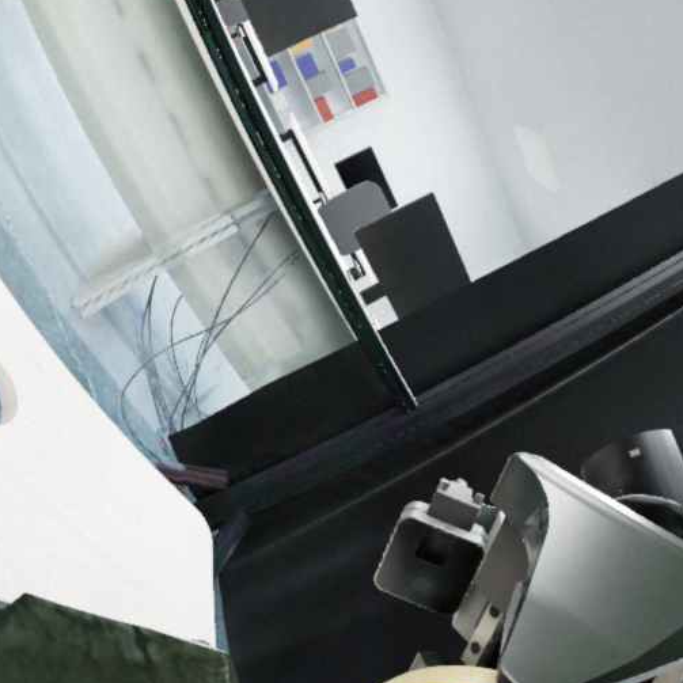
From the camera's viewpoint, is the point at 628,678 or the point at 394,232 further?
the point at 394,232

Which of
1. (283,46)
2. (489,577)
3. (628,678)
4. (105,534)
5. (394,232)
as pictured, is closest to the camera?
(628,678)

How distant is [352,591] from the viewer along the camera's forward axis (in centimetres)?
108.9

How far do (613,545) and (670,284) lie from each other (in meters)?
1.29

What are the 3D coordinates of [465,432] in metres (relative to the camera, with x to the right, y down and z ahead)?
(0.314, 0.239, 1.452)

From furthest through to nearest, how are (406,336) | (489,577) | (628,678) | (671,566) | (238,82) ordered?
(406,336)
(238,82)
(489,577)
(671,566)
(628,678)

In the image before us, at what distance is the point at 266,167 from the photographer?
37.53 inches

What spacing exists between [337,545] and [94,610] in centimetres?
102.7

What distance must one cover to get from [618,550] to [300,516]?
143.6cm

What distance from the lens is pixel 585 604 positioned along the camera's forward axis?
120mm

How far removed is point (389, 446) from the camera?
1.32 m

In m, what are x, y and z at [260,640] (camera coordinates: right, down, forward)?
(-0.192, 0.609, 1.071)

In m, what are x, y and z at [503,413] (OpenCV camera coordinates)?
(0.410, 0.191, 1.431)

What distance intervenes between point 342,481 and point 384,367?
456 millimetres

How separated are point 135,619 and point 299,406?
109.8cm

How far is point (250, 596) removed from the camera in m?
1.26

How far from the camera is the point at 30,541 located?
302 mm

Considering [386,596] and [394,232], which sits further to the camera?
[394,232]

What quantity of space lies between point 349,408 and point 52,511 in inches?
43.84

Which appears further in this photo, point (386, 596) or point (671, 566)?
point (386, 596)

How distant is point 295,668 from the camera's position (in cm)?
95.7

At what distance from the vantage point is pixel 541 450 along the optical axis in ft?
3.83

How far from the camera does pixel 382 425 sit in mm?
1313
